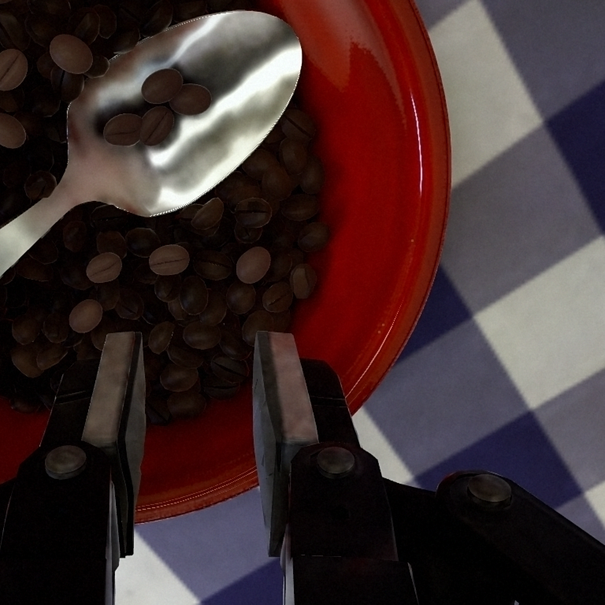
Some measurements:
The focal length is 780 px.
Which is closest to the pincers, the surface at (252, 34) or the coffee bean near (87, 321)?
Nearer: the coffee bean near (87, 321)

How far away from the viewer does the surface at (557, 175) sit? [inches]
Maybe 8.7 inches.

how much do we translate the arm in the plane perpendicular to the gripper's axis to target the surface at (557, 175)
[inches]
Shift 4.0 inches right and 0.5 inches up.

How far from the camera would you say the surface at (157, 141) is? [inches]
7.7 inches.

How should I move, left or right, to get my gripper in line with the surface at (157, 141)?
From what I can see, left.

